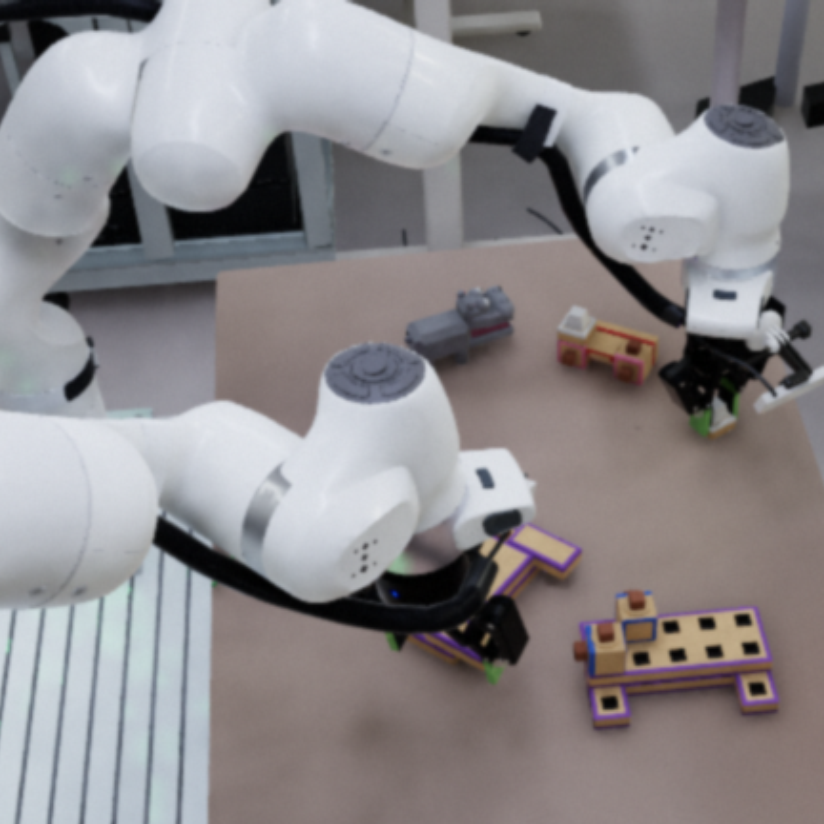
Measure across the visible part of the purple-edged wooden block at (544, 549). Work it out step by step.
True size ~ 6.5 cm
Edges: (513, 534), (575, 565)
Size in pixels = sqrt((575 - 513)**2 + (565 - 534)**2) = 69 px
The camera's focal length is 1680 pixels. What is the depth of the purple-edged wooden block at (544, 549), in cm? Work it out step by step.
Distance from the camera = focal length * true size / size in pixels = 1680 * 6.5 / 69 = 158.3 cm
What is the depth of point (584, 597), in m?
1.55
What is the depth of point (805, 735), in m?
1.43
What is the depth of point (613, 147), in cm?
149.1
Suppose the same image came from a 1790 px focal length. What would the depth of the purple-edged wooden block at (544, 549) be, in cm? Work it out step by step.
Distance from the camera = focal length * true size / size in pixels = 1790 * 6.5 / 69 = 168.6 cm
